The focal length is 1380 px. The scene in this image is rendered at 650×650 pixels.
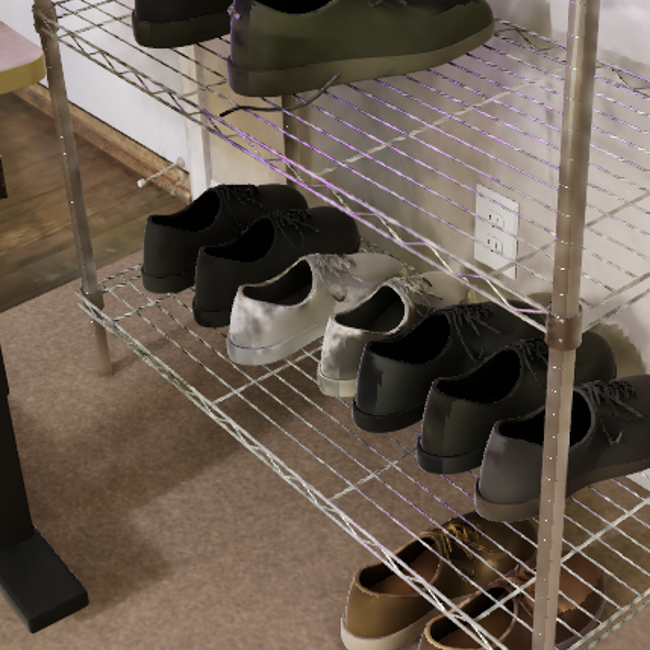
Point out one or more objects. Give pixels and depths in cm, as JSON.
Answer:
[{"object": "wire rack", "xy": [558, 388], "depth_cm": 118.8}, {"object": "dark shoe", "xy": [299, 37], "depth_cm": 146.2}]

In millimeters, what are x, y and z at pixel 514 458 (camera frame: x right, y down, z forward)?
(208, 146, 1530)

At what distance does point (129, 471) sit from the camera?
74.13 inches

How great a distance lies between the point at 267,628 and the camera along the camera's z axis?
1.651 meters

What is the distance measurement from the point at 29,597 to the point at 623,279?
81.4 centimetres

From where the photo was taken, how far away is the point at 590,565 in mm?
1647

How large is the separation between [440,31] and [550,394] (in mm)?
508

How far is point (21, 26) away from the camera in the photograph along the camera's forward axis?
2744 mm

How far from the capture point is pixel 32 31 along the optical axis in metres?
2.715

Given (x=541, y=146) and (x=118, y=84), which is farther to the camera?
(x=118, y=84)

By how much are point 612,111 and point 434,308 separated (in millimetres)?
353

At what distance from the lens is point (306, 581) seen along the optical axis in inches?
67.34

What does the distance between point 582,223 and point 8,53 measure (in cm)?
55.0

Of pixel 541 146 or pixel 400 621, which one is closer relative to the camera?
pixel 400 621

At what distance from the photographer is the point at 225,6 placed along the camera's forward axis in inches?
63.53

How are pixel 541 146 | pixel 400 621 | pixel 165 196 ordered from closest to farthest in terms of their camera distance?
pixel 400 621
pixel 541 146
pixel 165 196

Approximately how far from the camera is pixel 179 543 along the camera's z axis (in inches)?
69.68

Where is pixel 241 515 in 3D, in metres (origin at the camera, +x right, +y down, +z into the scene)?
(-0.108, 0.248, 1.807)
